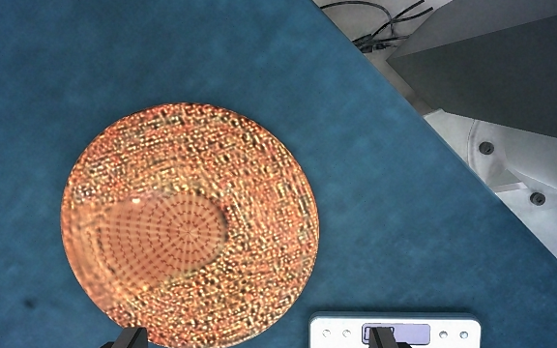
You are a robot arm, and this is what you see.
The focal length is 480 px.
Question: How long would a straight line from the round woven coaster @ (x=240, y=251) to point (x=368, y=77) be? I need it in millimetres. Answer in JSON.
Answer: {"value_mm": 127}

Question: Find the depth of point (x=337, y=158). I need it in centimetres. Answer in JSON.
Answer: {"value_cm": 27.8}

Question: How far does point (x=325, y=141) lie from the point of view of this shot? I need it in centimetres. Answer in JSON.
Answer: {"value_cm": 27.6}

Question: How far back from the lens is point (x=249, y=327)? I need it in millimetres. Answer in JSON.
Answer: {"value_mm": 296}

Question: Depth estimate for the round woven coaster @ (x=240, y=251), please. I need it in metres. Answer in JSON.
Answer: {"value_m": 0.287}

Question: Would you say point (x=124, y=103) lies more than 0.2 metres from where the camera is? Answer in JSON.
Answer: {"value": true}

